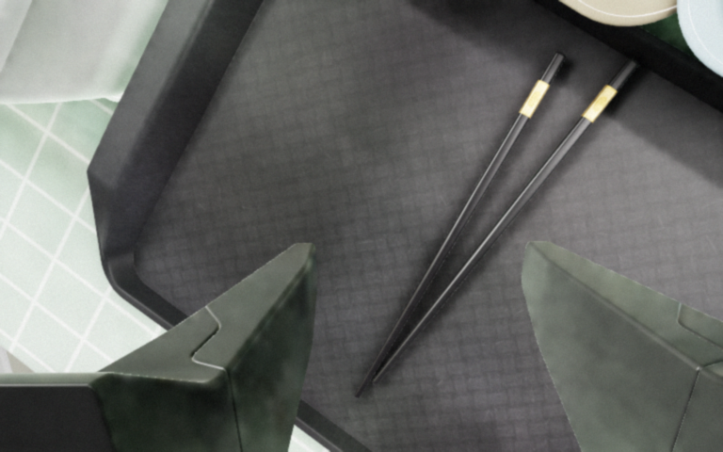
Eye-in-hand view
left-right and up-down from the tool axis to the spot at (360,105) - left: 1.6 centimeters; down: 1.4 centimeters
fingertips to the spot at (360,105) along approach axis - 21.5 centimeters
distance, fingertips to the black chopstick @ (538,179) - 19.9 centimeters
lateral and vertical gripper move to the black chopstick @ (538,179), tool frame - right: 8.3 centimeters; down: 4.6 centimeters
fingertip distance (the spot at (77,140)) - 33.4 centimeters
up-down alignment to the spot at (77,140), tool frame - down: 4.8 centimeters
